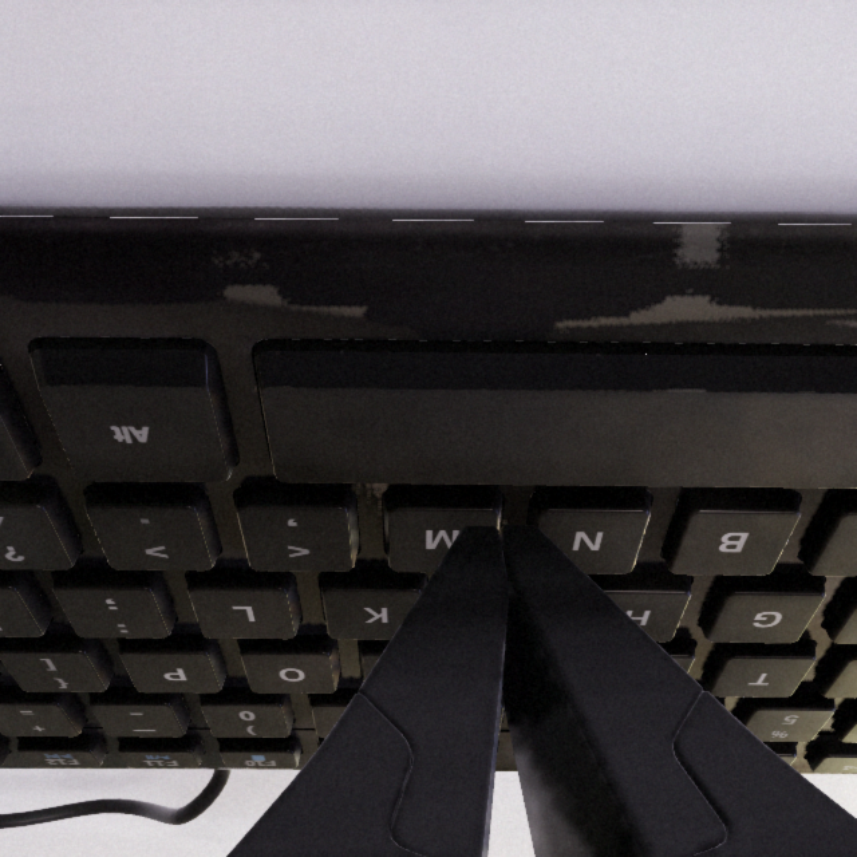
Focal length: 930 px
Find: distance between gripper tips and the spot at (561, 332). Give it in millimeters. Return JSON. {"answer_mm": 26}
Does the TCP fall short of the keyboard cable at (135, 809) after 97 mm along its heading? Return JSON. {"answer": false}
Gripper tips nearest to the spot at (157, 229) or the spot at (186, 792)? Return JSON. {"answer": "spot at (157, 229)"}
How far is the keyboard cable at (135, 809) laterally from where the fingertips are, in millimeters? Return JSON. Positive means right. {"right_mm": -91}
